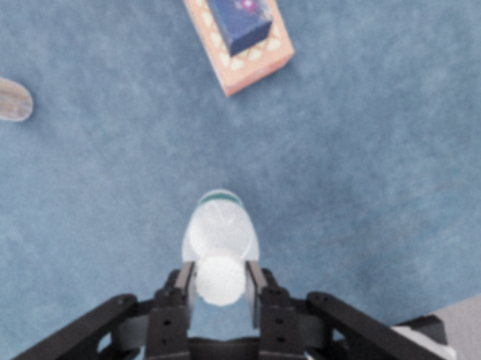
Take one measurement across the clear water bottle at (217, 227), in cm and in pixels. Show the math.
Actual span ≈ 5.3 cm
Edge pixels: (186, 229), (253, 225)
Span in the image = √((253 − 186)² + (229 − 225)²) = 67 px
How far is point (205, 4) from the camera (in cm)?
29.7
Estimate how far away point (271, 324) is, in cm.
8.2
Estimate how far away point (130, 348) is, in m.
0.106
